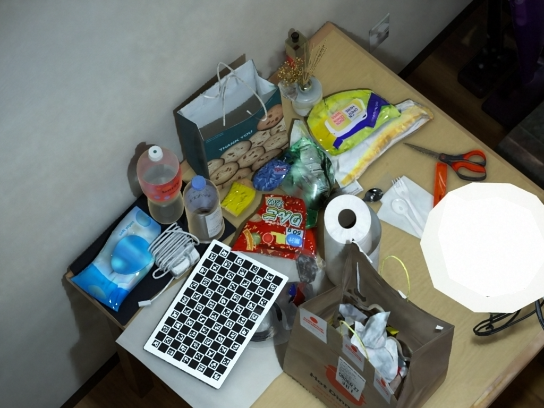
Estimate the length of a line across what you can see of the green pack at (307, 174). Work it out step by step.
Actual span ~ 14.4 cm
Edges: (280, 155), (331, 190)
Span in the image = sqrt((331 - 280)**2 + (190 - 155)**2) = 62 px
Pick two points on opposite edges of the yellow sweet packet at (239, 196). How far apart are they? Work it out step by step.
Actual span ~ 5.9 cm
Edges: (229, 191), (251, 203)
Span in the image = sqrt((251 - 229)**2 + (203 - 191)**2) = 25 px
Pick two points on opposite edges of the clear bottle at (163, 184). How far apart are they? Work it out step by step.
Actual span ~ 9.2 cm
Edges: (141, 189), (182, 180)
Span in the image = sqrt((182 - 141)**2 + (189 - 180)**2) = 42 px
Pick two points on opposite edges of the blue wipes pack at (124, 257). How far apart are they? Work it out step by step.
Actual span ~ 22.8 cm
Edges: (93, 296), (154, 221)
Span in the image = sqrt((154 - 93)**2 + (296 - 221)**2) = 97 px
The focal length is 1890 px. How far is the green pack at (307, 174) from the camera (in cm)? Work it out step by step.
Distance = focal length * actual span / span in the image = 1890 * 14.4 / 62 = 439.0 cm
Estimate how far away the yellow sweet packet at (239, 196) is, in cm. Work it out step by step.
Distance = focal length * actual span / span in the image = 1890 * 5.9 / 25 = 446.0 cm
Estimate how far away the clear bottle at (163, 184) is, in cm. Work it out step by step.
Distance = focal length * actual span / span in the image = 1890 * 9.2 / 42 = 414.0 cm
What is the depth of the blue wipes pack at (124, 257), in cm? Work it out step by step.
Distance = focal length * actual span / span in the image = 1890 * 22.8 / 97 = 444.2 cm
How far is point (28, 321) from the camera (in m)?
4.385
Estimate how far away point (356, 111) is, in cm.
443.3
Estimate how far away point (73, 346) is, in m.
4.711
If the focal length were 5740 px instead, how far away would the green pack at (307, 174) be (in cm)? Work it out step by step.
Distance = focal length * actual span / span in the image = 5740 * 14.4 / 62 = 1333.2 cm
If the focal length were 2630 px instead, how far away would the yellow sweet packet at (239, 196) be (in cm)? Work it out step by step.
Distance = focal length * actual span / span in the image = 2630 * 5.9 / 25 = 620.7 cm
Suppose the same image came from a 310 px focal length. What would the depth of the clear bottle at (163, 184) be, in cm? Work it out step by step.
Distance = focal length * actual span / span in the image = 310 * 9.2 / 42 = 67.9 cm
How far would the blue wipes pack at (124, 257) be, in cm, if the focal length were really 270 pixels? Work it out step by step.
Distance = focal length * actual span / span in the image = 270 * 22.8 / 97 = 63.5 cm
